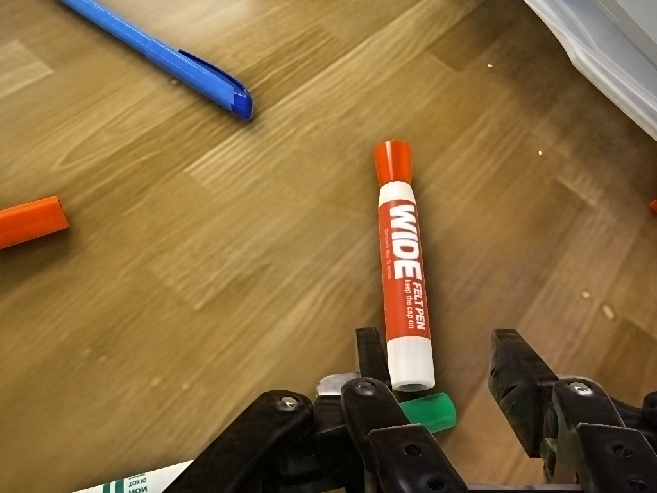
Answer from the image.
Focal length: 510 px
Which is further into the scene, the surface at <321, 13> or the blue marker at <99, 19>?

the surface at <321, 13>

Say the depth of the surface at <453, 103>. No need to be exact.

12 in

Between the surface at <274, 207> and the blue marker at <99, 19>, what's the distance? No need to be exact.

5 in

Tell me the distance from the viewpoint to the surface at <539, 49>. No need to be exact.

13 in

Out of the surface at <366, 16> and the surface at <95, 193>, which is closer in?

the surface at <95, 193>

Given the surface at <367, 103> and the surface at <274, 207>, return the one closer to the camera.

the surface at <274, 207>

